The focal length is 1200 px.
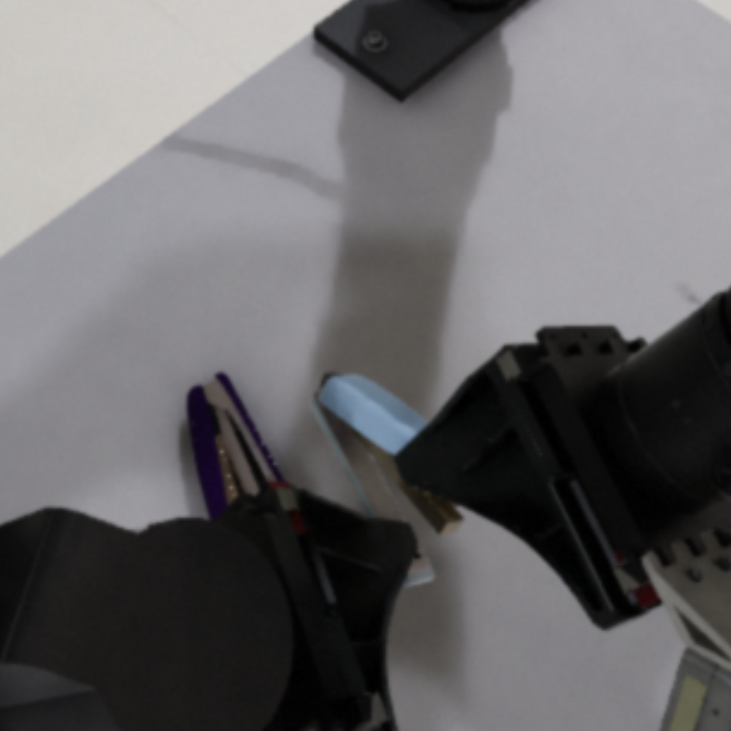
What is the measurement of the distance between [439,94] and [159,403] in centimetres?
25.7

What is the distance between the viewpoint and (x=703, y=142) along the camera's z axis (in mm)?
709

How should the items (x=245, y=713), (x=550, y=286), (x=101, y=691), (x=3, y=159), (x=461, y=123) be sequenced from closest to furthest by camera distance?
(x=101, y=691) → (x=245, y=713) → (x=550, y=286) → (x=461, y=123) → (x=3, y=159)

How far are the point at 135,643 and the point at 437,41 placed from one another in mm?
530

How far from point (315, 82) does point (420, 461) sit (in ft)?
1.11

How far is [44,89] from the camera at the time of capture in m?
1.68

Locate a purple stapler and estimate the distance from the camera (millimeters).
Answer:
[207,449], 589 millimeters

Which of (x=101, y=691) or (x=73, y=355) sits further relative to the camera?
(x=73, y=355)

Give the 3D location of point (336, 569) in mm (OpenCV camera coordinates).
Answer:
(-10, 75, 449)

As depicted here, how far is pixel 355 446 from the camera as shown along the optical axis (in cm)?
51.3

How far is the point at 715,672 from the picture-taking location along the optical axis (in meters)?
0.37

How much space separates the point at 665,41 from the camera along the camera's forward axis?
748 millimetres

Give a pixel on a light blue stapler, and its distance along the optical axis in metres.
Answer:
(358,403), 0.496 metres

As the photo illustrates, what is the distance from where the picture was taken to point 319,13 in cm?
176.0

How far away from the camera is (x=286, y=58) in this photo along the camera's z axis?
0.74 m

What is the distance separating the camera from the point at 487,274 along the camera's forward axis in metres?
0.66

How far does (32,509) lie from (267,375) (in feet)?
0.43

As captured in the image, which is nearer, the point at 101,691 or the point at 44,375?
the point at 101,691

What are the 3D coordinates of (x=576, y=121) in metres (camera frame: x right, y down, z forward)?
(0.128, -0.148, 0.716)
